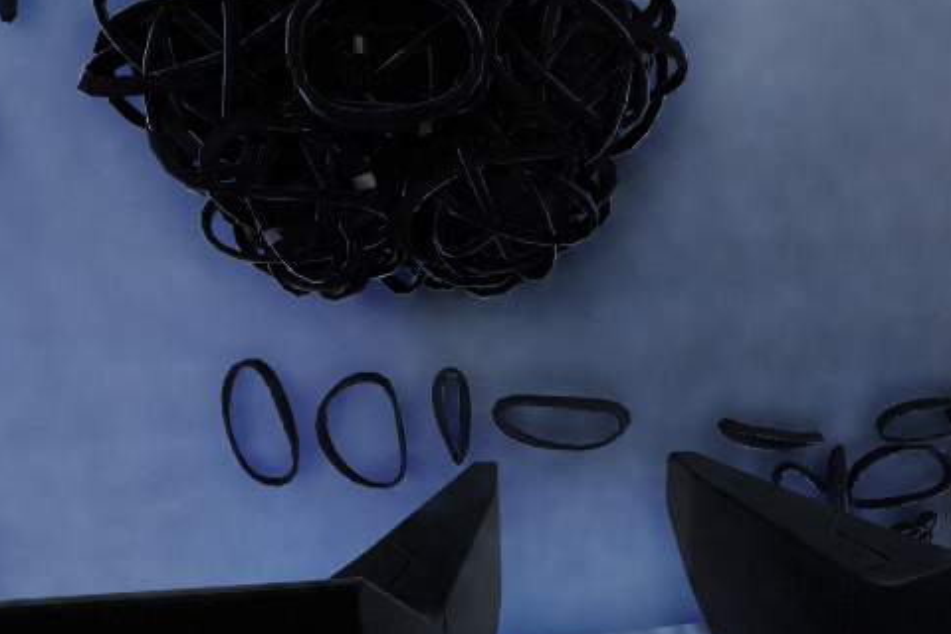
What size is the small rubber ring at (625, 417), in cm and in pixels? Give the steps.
Physical size ≈ 2.5 cm
Edge pixels: (493, 420), (627, 426)
Size in pixels = √((627 - 493)² + (426 - 420)²) = 134 px
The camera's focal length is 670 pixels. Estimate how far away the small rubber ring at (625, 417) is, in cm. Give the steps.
Distance from the camera = focal length · physical size / size in pixels = 670 · 2.5 / 134 = 12.5 cm
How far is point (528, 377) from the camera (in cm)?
12.3
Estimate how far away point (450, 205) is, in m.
0.09
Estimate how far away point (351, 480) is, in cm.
12.2
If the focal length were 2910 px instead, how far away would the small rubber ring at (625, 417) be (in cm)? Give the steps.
Distance from the camera = focal length · physical size / size in pixels = 2910 · 2.5 / 134 = 54.3 cm
